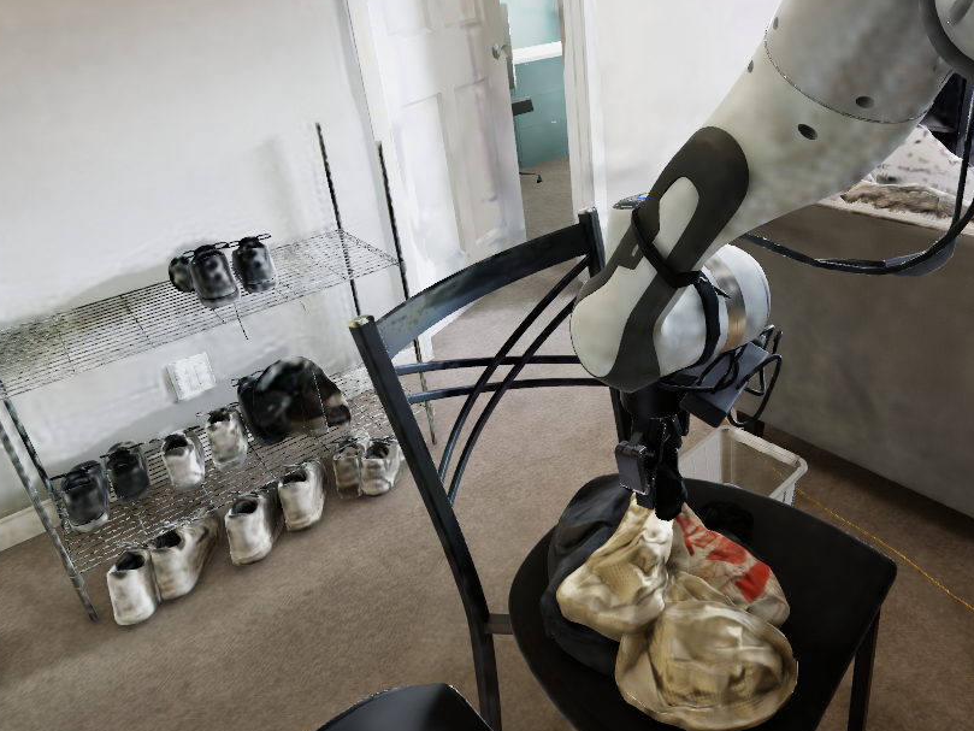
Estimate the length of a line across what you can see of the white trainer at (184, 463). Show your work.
Actual size ≈ 15.3 cm
Endpoints: (173, 432), (194, 488)
Size in the image = √((194 − 173)² + (488 − 432)²) = 60 px
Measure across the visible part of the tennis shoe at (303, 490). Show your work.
Actual size ≈ 15.3 cm
Endpoints: (299, 469), (312, 528)
Size in the image = √((312 − 299)² + (528 − 469)²) = 60 px
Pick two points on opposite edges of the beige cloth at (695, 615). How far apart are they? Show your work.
Actual size ≈ 23.4 cm
Endpoints: (626, 701), (747, 551)
Size in the image = √((747 − 626)² + (701 − 551)²) = 193 px
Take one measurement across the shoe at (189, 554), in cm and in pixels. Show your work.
Actual size ≈ 13.1 cm
Endpoints: (176, 528), (200, 576)
Size in the image = √((200 − 176)² + (576 − 528)²) = 54 px
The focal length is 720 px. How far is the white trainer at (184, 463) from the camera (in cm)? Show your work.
Distance from the camera = focal length × actual size ÷ size in the image = 720 × 15.3 ÷ 60 = 183.6 cm
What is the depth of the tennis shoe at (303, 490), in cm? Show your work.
Distance from the camera = focal length × actual size ÷ size in the image = 720 × 15.3 ÷ 60 = 183.6 cm
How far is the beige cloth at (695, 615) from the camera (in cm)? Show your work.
Distance from the camera = focal length × actual size ÷ size in the image = 720 × 23.4 ÷ 193 = 87.3 cm
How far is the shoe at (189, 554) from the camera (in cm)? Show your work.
Distance from the camera = focal length × actual size ÷ size in the image = 720 × 13.1 ÷ 54 = 174.7 cm
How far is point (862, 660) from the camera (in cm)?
110.2
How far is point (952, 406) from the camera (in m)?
1.424
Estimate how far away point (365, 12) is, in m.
2.086
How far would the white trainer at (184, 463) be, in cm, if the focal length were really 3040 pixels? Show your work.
Distance from the camera = focal length × actual size ÷ size in the image = 3040 × 15.3 ÷ 60 = 775.2 cm
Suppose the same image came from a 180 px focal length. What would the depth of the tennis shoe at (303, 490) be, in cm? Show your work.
Distance from the camera = focal length × actual size ÷ size in the image = 180 × 15.3 ÷ 60 = 45.9 cm
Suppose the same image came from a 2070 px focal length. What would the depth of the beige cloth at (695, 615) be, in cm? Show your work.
Distance from the camera = focal length × actual size ÷ size in the image = 2070 × 23.4 ÷ 193 = 251.0 cm
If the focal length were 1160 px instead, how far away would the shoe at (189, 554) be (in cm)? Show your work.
Distance from the camera = focal length × actual size ÷ size in the image = 1160 × 13.1 ÷ 54 = 281.4 cm
